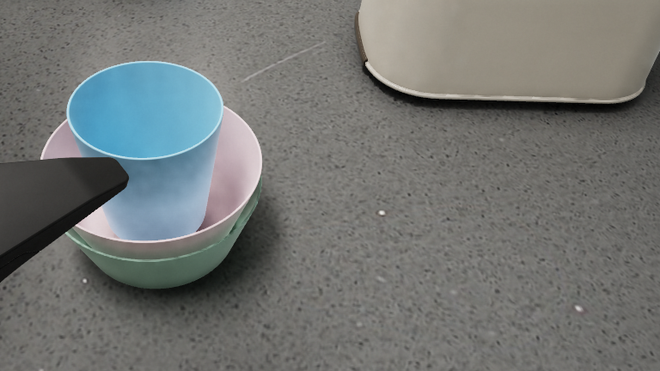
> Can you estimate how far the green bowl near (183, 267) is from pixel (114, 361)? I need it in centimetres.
5.8 cm.
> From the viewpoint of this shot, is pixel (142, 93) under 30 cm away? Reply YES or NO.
NO.
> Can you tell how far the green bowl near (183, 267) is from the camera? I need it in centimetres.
35.2 cm.
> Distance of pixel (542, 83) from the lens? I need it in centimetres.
50.9 cm.
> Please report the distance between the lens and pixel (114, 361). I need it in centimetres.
34.4 cm.
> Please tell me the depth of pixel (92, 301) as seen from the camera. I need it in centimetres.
36.7 cm.
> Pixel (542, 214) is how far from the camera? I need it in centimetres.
45.0 cm.
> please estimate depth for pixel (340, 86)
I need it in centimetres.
52.1 cm.
